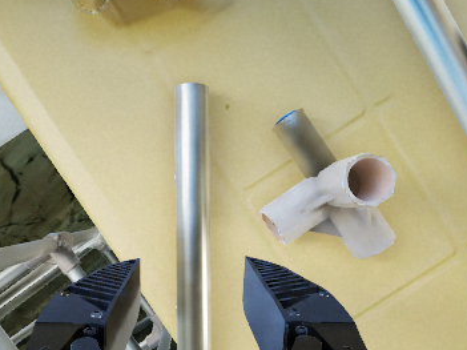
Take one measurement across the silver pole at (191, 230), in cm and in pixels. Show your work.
Real size ≈ 2.1 cm
Edge pixels: (175, 231), (209, 230)
Apparent size = √((209 - 175)² + (231 - 230)²) = 34 px
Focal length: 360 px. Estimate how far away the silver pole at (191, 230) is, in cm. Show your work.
Distance from the camera = focal length × real size / apparent size = 360 × 2.1 / 34 = 22.2 cm
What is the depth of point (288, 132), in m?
0.21
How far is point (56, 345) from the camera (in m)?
0.10
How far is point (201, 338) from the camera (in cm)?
21.7
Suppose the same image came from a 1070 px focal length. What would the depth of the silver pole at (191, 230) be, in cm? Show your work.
Distance from the camera = focal length × real size / apparent size = 1070 × 2.1 / 34 = 66.1 cm
